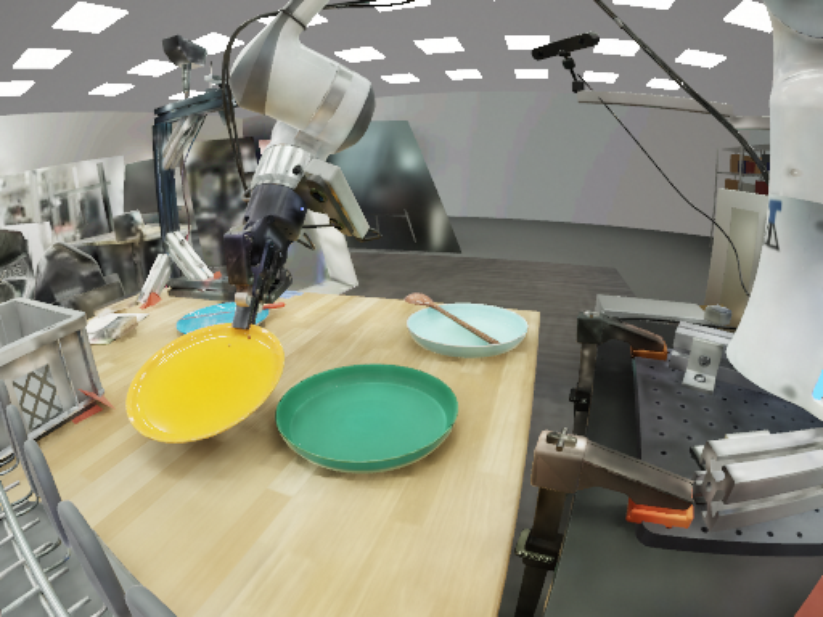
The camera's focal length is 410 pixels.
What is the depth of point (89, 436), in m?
0.35
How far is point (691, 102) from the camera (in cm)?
63.7
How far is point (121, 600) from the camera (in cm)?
10.1
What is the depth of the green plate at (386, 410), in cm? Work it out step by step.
True size: about 18.3 cm
Edge pixels: (275, 418), (456, 418)
Size in the image = 456 - 275 = 181 px
Depth = focal length * true size / size in the image = 410 * 18.3 / 181 = 41.5 cm
